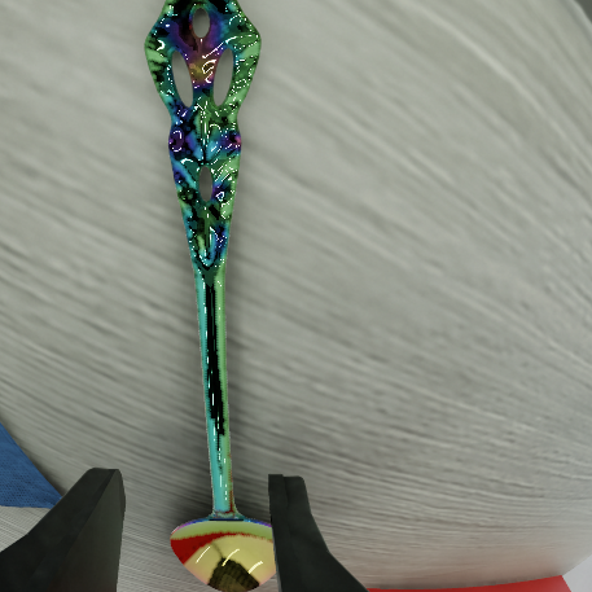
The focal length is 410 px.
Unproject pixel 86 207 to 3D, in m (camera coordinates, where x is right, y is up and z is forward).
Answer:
(-0.044, 0.018, 0.076)

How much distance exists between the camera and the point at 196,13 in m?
0.061

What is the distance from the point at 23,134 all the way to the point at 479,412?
145 mm

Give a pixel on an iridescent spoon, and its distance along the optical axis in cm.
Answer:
(235, 548), 14.2 cm

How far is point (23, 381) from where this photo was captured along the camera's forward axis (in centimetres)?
9.6

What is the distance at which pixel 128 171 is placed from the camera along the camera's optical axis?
7.4 cm

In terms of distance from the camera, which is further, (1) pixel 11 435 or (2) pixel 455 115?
(1) pixel 11 435

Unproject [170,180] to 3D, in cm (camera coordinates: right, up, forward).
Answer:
(-2.5, 2.3, 7.6)

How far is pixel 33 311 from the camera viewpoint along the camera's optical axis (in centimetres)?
8.6

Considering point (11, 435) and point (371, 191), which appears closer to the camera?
point (371, 191)

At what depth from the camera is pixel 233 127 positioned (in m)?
0.069

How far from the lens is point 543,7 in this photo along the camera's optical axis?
0.212 feet

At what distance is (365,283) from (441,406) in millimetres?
51

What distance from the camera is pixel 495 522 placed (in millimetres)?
167

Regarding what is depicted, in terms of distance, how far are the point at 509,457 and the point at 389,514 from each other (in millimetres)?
51

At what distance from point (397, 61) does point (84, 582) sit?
113 mm

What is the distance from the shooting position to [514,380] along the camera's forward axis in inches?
4.54

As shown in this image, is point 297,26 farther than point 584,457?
No
